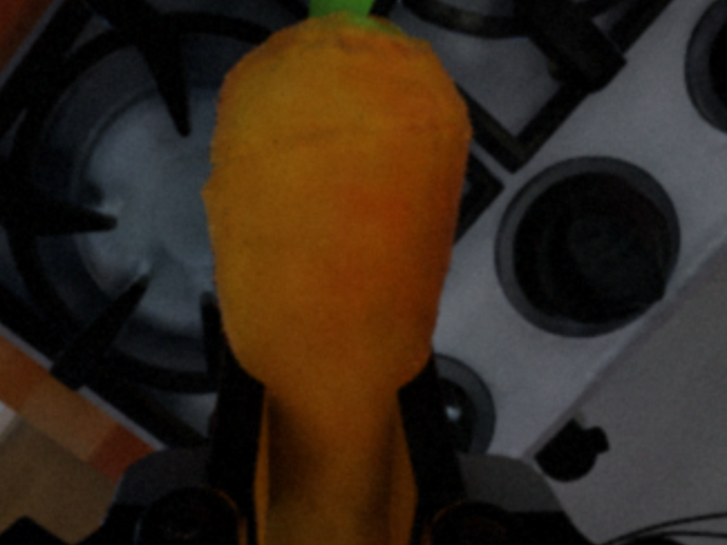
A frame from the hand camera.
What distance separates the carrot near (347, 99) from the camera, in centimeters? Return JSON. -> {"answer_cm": 9.0}
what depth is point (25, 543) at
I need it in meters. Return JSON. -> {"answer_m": 0.073}
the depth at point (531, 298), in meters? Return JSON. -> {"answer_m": 0.225}
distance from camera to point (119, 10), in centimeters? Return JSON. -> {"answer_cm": 17.9}
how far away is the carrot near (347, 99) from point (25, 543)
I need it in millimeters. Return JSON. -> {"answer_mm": 67}
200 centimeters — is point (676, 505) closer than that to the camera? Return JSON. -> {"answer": true}
